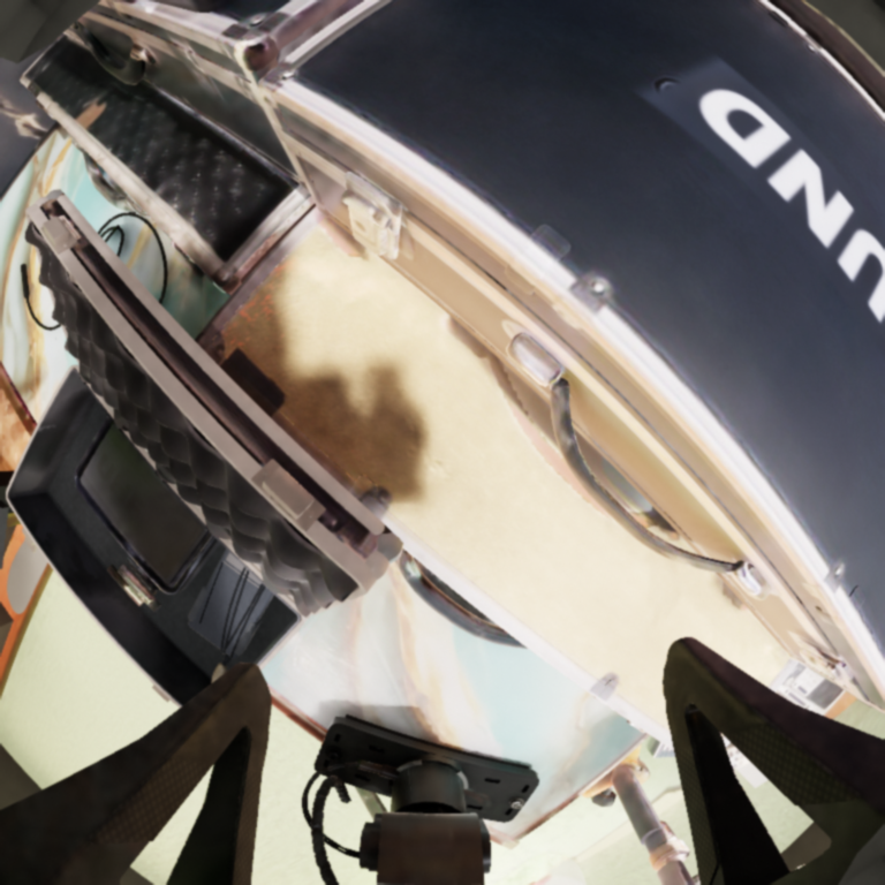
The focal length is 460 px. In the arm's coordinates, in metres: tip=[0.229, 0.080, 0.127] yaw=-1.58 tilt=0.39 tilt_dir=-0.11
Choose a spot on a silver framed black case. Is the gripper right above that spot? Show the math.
Silver framed black case: pixel (130, 331)
Spot straight below the gripper: (444, 531)
Gap right in the image ≈ -0.125 m
Gap up in the image ≈ 0.101 m
Image right, in the arm's axes = (cos(yaw), sin(yaw)) = (cos(-1.58), sin(-1.58)) = (-0.009, -1.000)
Image up, in the arm's axes = (-sin(yaw), cos(yaw)) = (1.000, -0.009)
Move = gap right × image right + gap up × image up = -0.125 × (-0.009, -1.000) + 0.101 × (1.000, -0.009) = (0.102, 0.124) m
Target = tip + move = (0.229, 0.080) + (0.102, 0.124) = (0.331, 0.204) m
Length of the move = √(0.102² + 0.124²) = 0.161 m
Lined up (within 0.02 m)? 0.161 ≥ 0.02, so no
